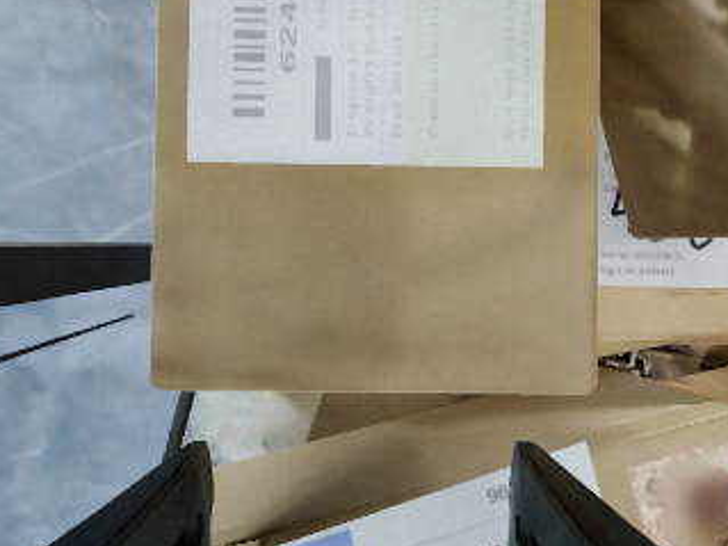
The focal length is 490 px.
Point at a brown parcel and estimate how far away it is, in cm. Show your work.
Pixel: (300, 181)
Opposite edges: (155, 106), (599, 109)
Size in pixels = sqrt((599 - 155)^2 + (109 - 106)^2) = 444 px
Actual size ≈ 9.3 cm
Depth = focal length * actual size / size in pixels = 490 * 9.3 / 444 = 10.3 cm
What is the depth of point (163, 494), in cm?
7.1
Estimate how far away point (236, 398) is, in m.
0.45
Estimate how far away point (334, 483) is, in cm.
14.0
